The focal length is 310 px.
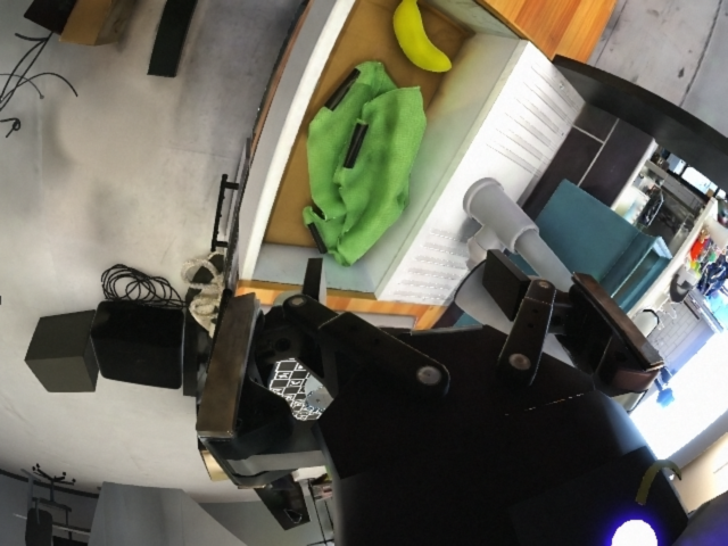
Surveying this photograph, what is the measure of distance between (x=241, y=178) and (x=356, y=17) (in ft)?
1.511

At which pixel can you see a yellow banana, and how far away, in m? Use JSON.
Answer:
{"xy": [423, 56], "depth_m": 0.248}

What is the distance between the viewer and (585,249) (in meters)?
0.228

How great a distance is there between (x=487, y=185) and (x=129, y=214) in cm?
90.6

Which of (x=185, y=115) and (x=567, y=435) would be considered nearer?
(x=567, y=435)

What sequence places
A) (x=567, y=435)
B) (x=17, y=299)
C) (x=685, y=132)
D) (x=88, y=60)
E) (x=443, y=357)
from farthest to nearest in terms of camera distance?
(x=17, y=299)
(x=88, y=60)
(x=685, y=132)
(x=443, y=357)
(x=567, y=435)

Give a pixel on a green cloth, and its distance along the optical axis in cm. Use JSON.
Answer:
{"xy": [367, 182], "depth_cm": 34.1}

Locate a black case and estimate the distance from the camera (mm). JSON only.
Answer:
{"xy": [130, 349], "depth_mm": 835}

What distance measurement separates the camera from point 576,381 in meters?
0.073

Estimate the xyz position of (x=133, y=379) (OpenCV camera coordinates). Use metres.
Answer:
(-0.891, 0.412, 0.939)

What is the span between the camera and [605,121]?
9.20 inches

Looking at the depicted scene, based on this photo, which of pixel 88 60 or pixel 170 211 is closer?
pixel 88 60

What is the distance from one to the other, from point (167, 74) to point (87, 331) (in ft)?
2.915

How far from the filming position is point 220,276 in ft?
2.936

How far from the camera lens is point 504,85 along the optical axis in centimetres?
22.6

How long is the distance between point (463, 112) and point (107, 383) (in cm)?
180.4

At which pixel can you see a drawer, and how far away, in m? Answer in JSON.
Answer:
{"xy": [246, 157], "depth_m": 0.582}

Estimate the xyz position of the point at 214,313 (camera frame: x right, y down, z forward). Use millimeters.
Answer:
(-515, 139, 992)

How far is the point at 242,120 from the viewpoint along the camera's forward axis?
67.2 centimetres

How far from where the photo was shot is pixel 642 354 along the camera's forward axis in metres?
0.071

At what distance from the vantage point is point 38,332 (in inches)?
28.46
